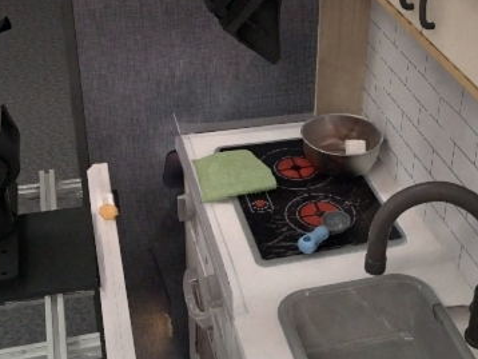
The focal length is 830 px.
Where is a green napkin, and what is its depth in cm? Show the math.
Pixel: (247, 178)
Endpoints: (199, 180), (266, 166)
Size in pixels = √((266 - 199)² + (180 - 166)²) = 68 px
True size ≈ 9.6 cm
Distance from the camera = focal length × true size / size in pixels = 830 × 9.6 / 68 = 117.2 cm
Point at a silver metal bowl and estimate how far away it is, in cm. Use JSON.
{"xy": [322, 146], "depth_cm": 122.7}
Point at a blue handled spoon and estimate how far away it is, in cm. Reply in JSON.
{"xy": [314, 238], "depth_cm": 101.3}
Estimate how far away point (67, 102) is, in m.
2.660
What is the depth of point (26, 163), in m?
2.338
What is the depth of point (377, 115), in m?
1.215
